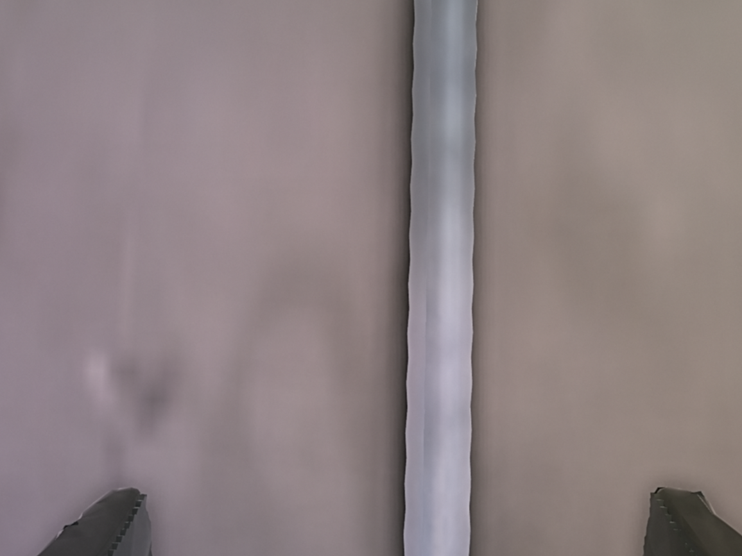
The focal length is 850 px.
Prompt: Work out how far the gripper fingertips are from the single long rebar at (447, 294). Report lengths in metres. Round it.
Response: 0.03 metres

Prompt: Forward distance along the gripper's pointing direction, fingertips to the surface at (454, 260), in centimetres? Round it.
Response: 2 centimetres

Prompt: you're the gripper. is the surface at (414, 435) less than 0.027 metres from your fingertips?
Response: Yes

